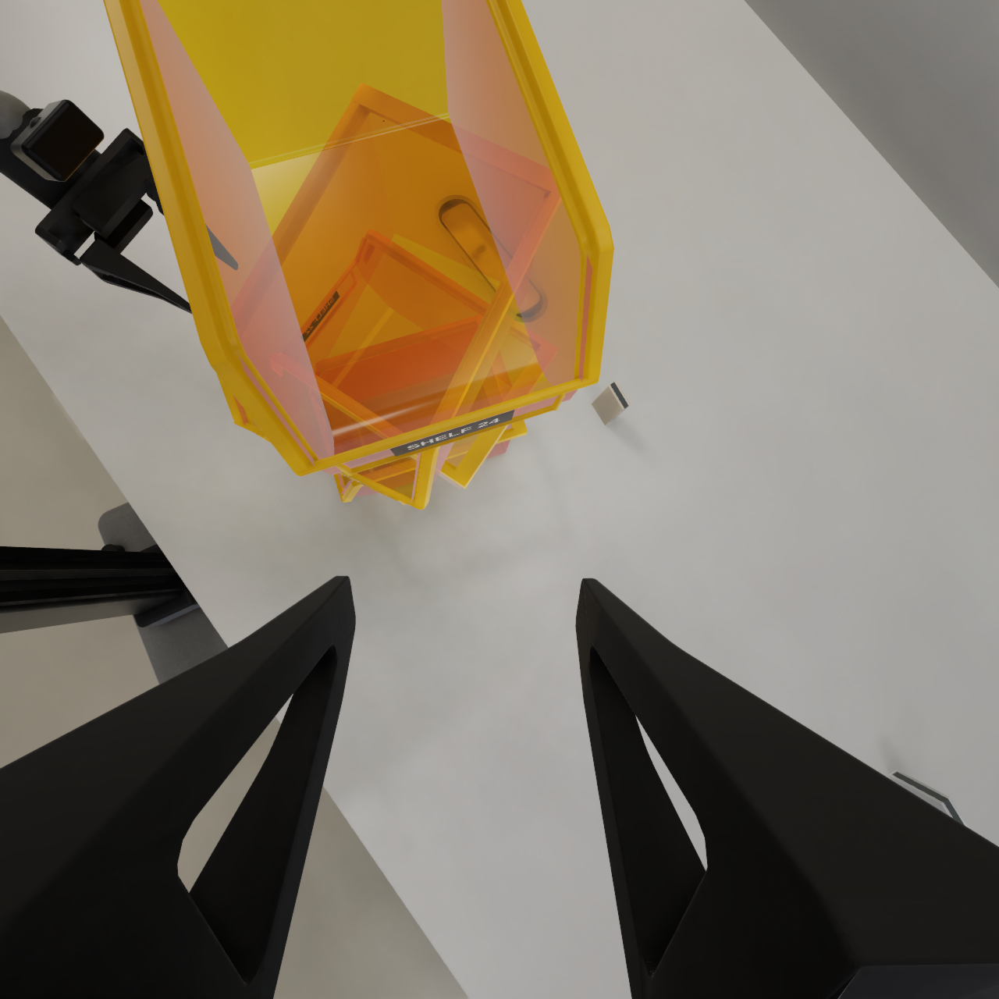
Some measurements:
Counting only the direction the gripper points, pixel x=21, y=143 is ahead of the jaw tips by 27.4 centimeters.
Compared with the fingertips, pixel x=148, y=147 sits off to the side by 11.2 centimeters to the left.
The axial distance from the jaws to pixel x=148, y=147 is 13.1 centimeters.
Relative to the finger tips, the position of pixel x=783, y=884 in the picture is lower.
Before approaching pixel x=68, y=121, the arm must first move 24.0 centimeters to the left and 11.7 centimeters up.
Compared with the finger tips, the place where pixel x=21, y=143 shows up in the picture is higher.
